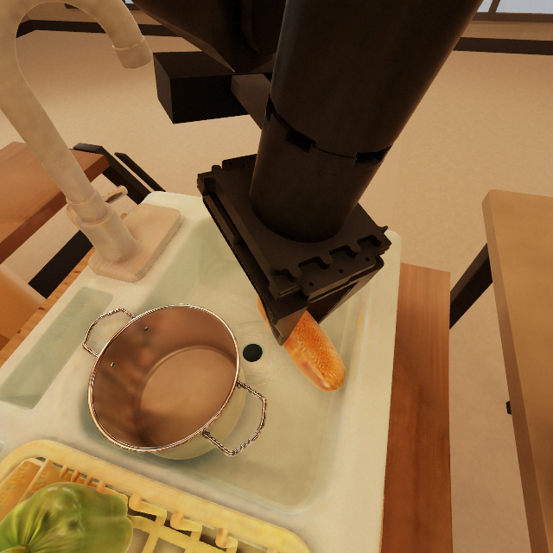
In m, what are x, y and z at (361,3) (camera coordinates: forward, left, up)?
(0.077, -0.022, 0.070)

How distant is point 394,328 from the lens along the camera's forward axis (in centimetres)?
21.6

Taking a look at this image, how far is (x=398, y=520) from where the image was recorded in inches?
8.85

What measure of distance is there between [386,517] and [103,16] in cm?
37.7

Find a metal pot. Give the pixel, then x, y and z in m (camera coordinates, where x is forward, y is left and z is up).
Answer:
(168, 367), at (0.261, 0.094, -0.079)

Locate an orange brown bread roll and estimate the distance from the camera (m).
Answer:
(301, 350), 0.214 m

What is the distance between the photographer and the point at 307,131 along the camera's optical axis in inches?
4.29

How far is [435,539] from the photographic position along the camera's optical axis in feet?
0.714

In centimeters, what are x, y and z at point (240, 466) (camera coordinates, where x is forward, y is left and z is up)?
(21.9, 2.6, -13.7)

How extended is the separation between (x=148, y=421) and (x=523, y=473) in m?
0.320

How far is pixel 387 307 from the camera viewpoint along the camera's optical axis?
0.742ft

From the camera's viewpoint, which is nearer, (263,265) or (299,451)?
(263,265)

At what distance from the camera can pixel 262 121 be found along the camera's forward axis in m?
0.158

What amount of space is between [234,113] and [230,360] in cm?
19.1

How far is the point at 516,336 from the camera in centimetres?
31.9

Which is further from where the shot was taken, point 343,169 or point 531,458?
point 531,458

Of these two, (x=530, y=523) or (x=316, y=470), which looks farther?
(x=530, y=523)

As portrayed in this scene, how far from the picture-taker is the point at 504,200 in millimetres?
447

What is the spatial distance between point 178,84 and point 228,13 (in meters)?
0.064

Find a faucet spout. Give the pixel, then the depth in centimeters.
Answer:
[81,196], 20.9 centimeters
